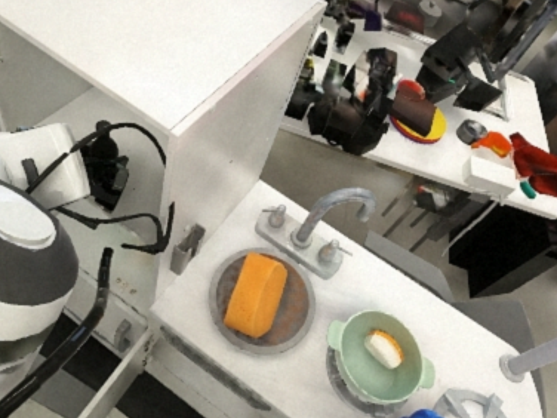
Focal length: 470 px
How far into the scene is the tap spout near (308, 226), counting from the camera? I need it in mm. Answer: 741 millimetres
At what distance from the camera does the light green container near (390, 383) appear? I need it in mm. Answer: 692 millimetres
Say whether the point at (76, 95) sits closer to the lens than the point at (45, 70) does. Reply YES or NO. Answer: NO
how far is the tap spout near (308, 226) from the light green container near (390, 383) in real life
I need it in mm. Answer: 246 millimetres
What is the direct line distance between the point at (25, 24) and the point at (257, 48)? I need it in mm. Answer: 216 millimetres
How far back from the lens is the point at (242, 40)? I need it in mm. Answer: 467 millimetres
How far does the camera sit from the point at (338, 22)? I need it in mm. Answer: 1581 millimetres
